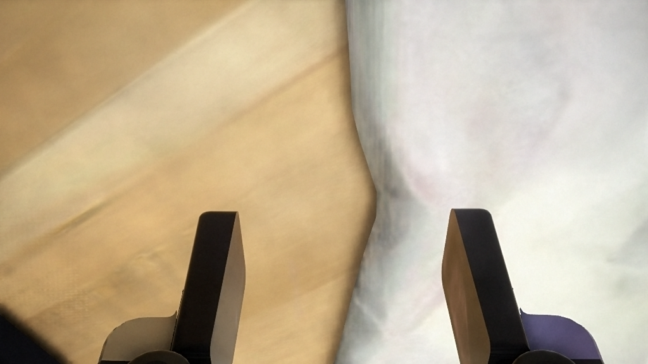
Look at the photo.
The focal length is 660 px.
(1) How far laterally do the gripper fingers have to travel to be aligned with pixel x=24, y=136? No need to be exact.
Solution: left 10 centimeters
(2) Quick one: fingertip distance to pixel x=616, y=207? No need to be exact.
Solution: 12 centimeters
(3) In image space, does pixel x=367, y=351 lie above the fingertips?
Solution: no
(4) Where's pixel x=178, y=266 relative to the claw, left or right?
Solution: left
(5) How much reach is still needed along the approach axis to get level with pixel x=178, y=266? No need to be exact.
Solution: 6 centimeters
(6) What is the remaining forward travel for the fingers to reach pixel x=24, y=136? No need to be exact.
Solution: 6 centimeters
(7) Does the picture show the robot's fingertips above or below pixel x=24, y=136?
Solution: below
